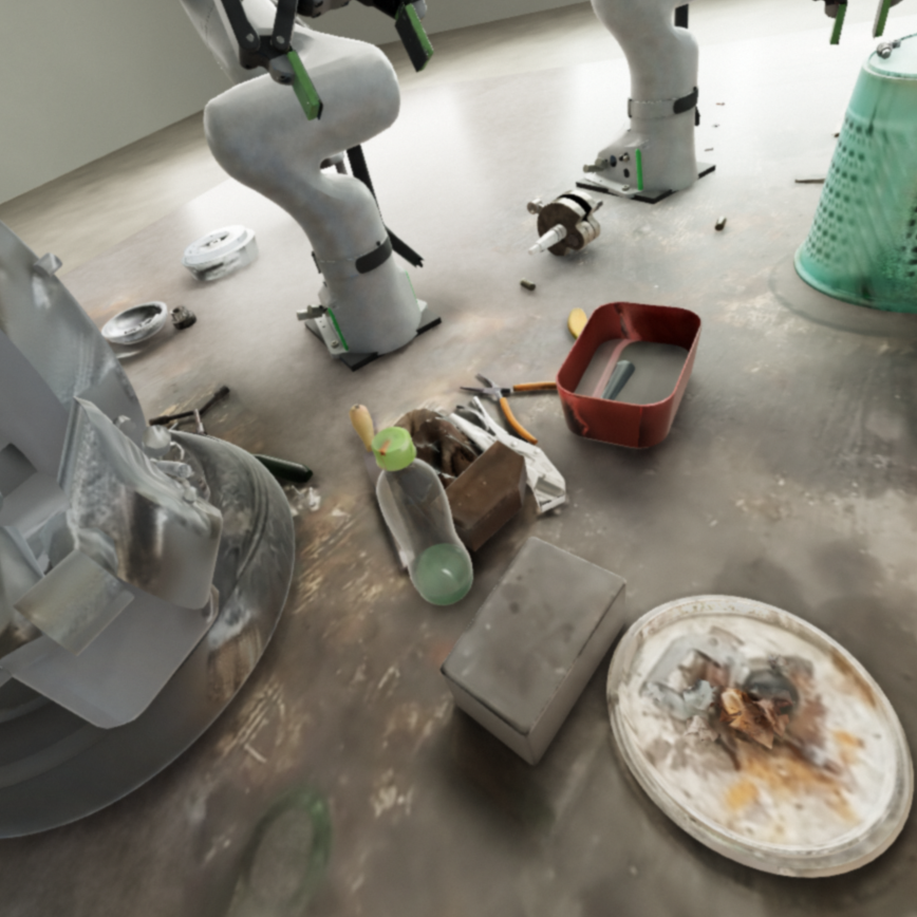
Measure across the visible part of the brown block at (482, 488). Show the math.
True span ≈ 6.7 cm
Edges: (464, 470), (510, 517)
Apparent span = √((510 − 464)² + (517 − 470)²) = 66 px
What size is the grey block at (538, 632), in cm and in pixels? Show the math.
True span ≈ 15.1 cm
Edges: (482, 725), (584, 559)
Apparent span = √((584 − 482)² + (725 − 559)²) = 195 px
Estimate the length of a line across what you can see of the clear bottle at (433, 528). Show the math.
True span ≈ 4.9 cm
Edges: (399, 543), (453, 521)
Apparent span = √((453 − 399)² + (543 − 521)²) = 58 px
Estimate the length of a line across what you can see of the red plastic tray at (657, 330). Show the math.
True span ≈ 13.2 cm
Edges: (566, 357), (686, 384)
Apparent span = √((686 − 566)² + (384 − 357)²) = 123 px
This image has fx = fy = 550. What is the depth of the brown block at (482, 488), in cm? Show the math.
Depth = focal length × true span ÷ apparent span = 550 × 6.7 ÷ 66 = 55.8 cm
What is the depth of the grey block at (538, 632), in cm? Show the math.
Depth = focal length × true span ÷ apparent span = 550 × 15.1 ÷ 195 = 42.6 cm
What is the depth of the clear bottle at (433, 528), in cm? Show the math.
Depth = focal length × true span ÷ apparent span = 550 × 4.9 ÷ 58 = 46.5 cm
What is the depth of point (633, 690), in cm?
42.1
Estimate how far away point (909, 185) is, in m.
0.598
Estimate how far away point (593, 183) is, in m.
1.137
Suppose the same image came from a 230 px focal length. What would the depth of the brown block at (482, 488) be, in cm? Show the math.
Depth = focal length × true span ÷ apparent span = 230 × 6.7 ÷ 66 = 23.3 cm
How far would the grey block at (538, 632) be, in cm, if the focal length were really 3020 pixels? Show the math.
Depth = focal length × true span ÷ apparent span = 3020 × 15.1 ÷ 195 = 233.9 cm
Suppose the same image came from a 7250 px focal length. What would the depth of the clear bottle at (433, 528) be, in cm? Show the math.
Depth = focal length × true span ÷ apparent span = 7250 × 4.9 ÷ 58 = 612.5 cm
